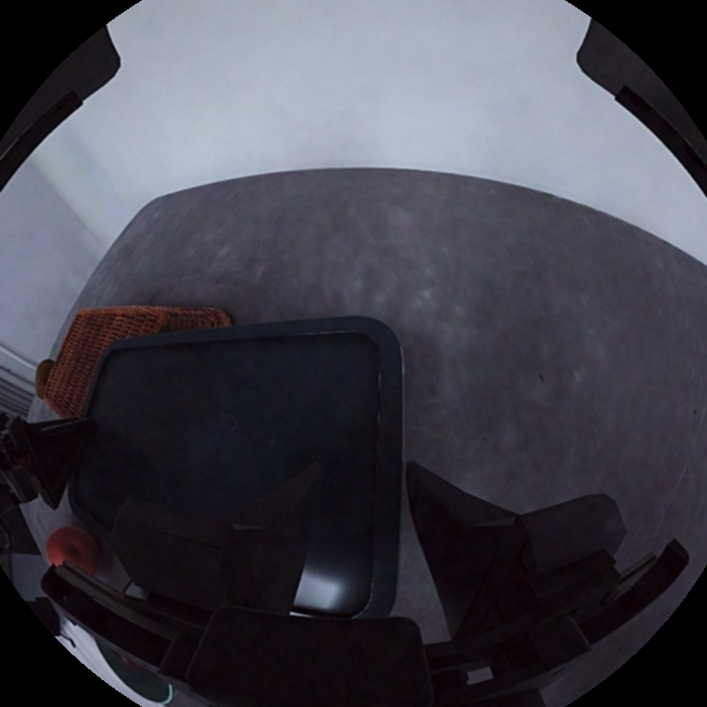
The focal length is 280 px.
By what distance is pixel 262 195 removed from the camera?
0.375 m

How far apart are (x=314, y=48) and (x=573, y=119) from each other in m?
0.325

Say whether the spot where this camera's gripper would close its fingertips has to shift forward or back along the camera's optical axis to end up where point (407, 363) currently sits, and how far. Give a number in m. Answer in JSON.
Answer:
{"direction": "forward", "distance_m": 0.107}

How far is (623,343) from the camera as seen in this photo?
18.9cm

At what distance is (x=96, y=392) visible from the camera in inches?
6.99

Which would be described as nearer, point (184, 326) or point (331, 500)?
point (331, 500)

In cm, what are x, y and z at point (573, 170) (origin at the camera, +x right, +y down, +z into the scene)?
(29.4, -24.5, 24.2)

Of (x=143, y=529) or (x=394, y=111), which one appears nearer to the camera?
(x=143, y=529)

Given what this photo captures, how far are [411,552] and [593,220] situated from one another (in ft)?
1.447

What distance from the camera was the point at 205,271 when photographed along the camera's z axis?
319 millimetres

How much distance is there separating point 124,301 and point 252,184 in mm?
285

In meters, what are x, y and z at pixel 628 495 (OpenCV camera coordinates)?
(0.230, 0.119, 0.135)

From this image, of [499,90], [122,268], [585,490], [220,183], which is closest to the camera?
[585,490]

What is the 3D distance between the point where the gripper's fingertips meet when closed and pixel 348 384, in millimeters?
47

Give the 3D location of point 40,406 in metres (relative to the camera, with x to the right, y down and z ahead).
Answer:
(-0.610, 0.103, 0.300)

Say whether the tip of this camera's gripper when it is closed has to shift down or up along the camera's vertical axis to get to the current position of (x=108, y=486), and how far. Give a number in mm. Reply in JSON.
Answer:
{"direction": "down", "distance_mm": 43}

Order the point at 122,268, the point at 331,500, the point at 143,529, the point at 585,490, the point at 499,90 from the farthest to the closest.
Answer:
the point at 122,268 → the point at 499,90 → the point at 585,490 → the point at 331,500 → the point at 143,529

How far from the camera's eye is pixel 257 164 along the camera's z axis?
0.400m

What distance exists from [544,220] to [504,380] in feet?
0.750

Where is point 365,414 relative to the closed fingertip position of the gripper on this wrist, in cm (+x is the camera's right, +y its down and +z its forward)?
(0.2, -2.5, 1.7)

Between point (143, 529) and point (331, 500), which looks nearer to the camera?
point (143, 529)

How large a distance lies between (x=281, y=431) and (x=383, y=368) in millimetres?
60

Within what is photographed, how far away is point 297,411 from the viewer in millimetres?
139

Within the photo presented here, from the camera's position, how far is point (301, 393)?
0.471 feet

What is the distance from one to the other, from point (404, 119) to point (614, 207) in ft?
1.081

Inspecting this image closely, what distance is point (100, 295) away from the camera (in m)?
0.374

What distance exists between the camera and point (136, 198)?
0.521 m
